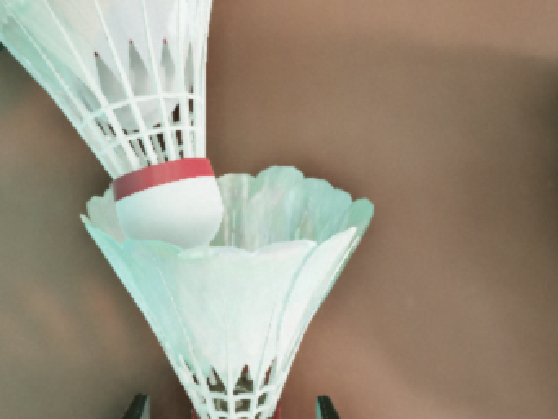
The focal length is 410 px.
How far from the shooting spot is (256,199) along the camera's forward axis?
122mm

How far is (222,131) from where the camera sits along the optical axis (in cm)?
12.5

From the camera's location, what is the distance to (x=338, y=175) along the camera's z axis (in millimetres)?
128

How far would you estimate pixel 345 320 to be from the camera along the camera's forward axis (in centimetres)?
12.7

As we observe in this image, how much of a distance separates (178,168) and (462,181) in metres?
0.09

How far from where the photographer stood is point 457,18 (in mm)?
134

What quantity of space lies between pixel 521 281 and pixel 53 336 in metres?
0.14

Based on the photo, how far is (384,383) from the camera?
0.418ft

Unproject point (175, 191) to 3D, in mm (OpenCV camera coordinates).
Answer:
(-21, -4, 80)

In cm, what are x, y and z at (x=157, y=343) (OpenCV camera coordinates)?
(-3.6, 3.8, 12.1)

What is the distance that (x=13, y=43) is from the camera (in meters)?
0.08

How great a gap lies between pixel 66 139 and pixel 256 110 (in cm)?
6.0

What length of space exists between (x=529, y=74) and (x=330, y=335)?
0.10 m

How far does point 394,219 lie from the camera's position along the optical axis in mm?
129
